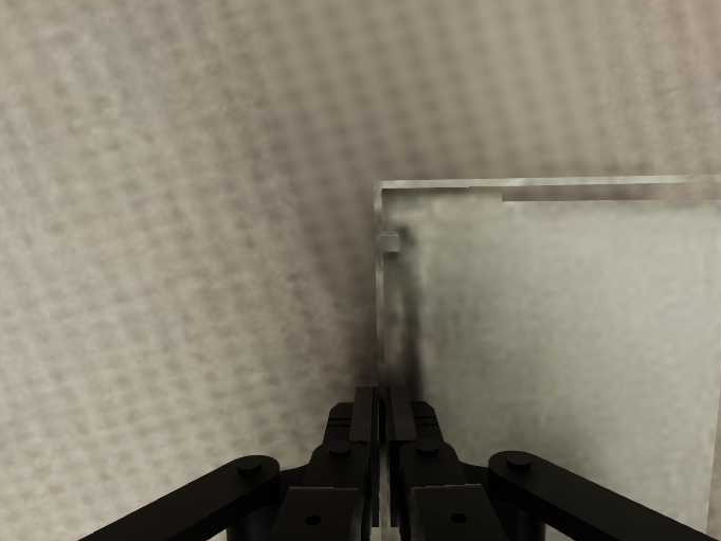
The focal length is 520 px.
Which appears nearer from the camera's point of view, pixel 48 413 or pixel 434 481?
pixel 434 481

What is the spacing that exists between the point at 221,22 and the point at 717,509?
27.5 cm

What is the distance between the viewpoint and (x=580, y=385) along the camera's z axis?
0.502ft

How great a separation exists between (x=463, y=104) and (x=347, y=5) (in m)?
0.053

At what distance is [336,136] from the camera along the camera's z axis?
0.191m

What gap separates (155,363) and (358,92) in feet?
0.432

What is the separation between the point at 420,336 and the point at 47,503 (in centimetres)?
18.2

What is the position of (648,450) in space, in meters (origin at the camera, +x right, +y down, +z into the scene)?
(0.088, 0.055, 0.156)

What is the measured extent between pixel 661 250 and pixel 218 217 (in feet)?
0.490

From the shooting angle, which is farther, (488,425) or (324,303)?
(324,303)

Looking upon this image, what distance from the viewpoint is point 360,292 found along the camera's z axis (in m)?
0.200

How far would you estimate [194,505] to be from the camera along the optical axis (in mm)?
94

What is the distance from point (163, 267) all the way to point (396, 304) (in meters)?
0.100

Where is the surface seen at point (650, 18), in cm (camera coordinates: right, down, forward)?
(10.2, -8.9, 18.1)

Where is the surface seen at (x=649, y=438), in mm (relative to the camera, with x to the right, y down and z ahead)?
(88, 52, 155)

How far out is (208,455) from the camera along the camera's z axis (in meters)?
0.213

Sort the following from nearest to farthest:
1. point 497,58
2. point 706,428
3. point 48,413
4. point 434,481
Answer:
1. point 434,481
2. point 706,428
3. point 497,58
4. point 48,413

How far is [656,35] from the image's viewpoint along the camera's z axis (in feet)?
0.598

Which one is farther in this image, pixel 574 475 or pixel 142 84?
pixel 142 84

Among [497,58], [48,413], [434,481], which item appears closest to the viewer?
[434,481]

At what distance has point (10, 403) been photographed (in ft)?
0.694

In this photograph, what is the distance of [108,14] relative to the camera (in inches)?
7.32

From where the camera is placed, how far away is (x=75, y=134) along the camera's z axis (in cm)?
19.3
